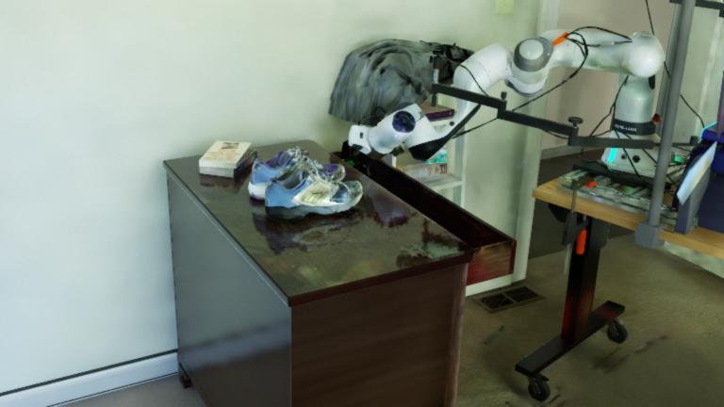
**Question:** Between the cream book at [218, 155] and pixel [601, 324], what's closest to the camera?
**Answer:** the cream book at [218, 155]

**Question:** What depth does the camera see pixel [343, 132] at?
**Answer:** ~2.74 m

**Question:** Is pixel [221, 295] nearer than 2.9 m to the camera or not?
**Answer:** yes

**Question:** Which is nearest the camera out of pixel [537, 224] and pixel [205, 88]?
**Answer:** pixel [205, 88]

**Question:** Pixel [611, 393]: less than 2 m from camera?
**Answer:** no

